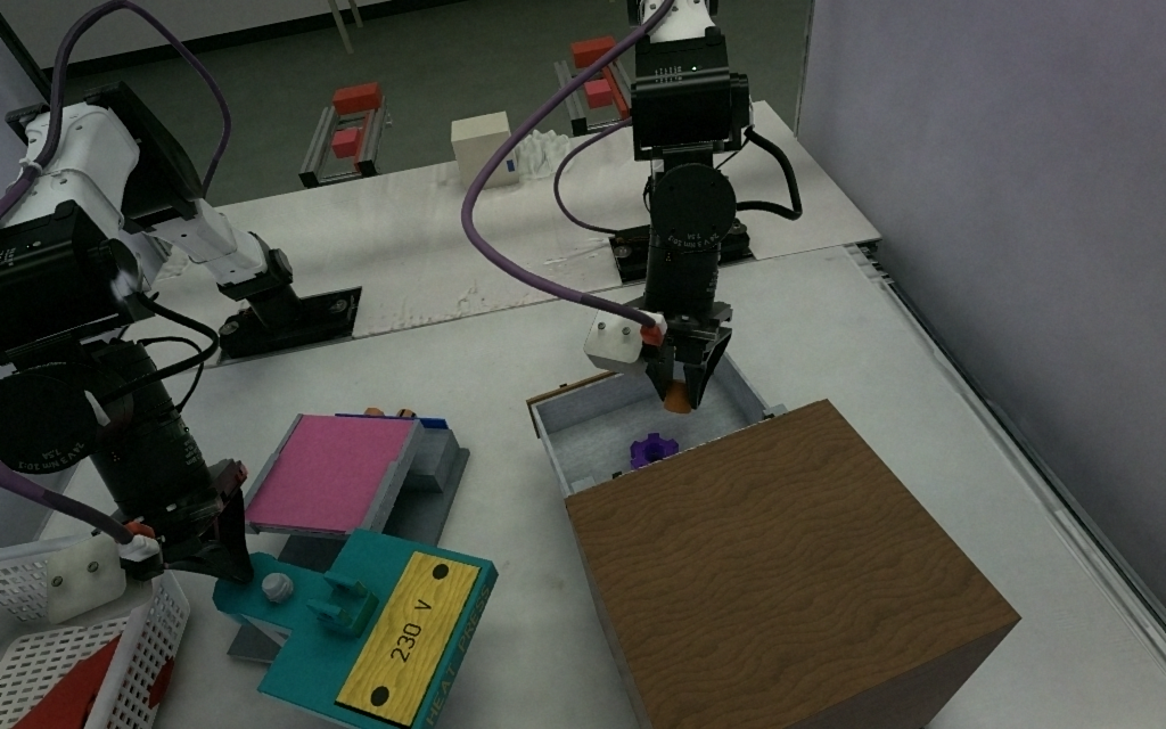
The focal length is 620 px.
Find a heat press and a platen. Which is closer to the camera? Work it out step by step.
Heat press: pixel (292, 619), depth ≈ 48.2 cm
Platen: pixel (300, 493), depth ≈ 60.1 cm
Depths: 48.2 < 60.1
Answer: heat press
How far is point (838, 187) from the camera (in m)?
1.035
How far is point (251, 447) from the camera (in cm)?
80.5
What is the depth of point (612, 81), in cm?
141.4
